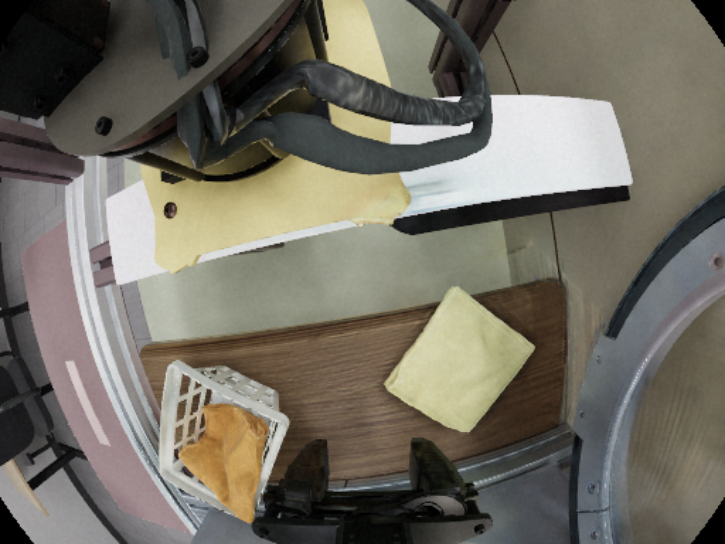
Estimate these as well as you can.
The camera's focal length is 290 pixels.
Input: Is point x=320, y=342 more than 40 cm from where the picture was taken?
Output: No.
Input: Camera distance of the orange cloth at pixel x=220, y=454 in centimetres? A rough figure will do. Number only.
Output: 23
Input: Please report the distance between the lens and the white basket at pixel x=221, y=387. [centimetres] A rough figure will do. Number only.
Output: 18
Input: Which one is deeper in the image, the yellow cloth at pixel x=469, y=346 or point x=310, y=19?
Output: yellow cloth at pixel x=469, y=346
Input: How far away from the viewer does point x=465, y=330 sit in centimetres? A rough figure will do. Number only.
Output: 23
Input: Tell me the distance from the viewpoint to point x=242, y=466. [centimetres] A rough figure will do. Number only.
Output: 20
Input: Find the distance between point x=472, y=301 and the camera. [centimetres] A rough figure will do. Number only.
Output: 22
